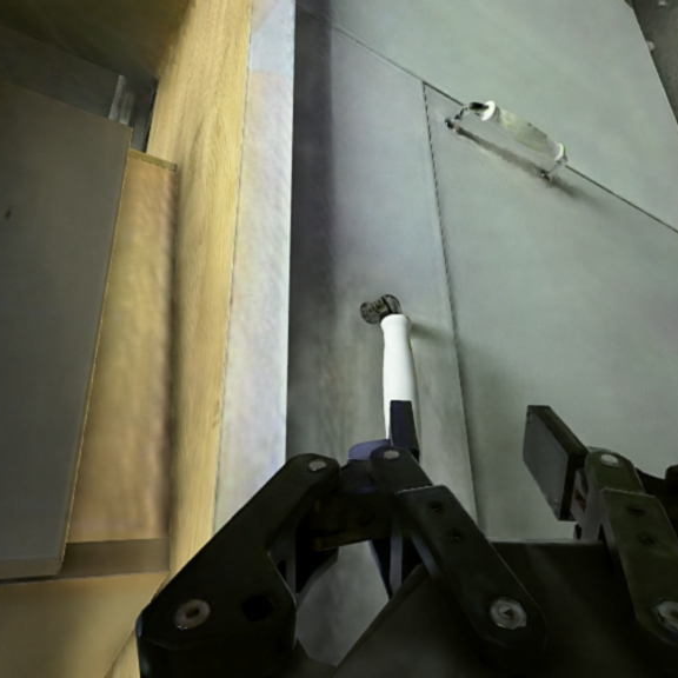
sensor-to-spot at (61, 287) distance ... 10.5 inches.
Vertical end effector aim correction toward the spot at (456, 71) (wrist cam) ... Up.
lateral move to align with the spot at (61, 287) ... 8.2 inches to the left.
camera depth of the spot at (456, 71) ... 18.1 inches.
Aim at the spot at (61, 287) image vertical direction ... Up.
